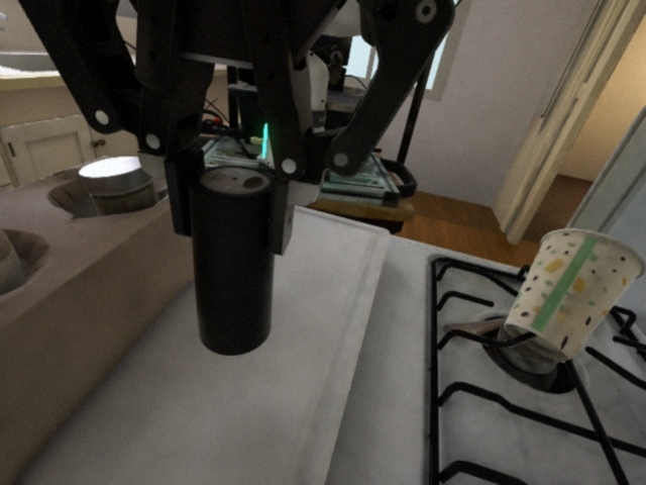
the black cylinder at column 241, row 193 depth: 4.8 inches.
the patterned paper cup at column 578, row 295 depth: 10.9 inches.
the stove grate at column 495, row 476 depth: 7.4 inches.
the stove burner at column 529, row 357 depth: 12.5 inches.
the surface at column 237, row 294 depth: 5.6 inches.
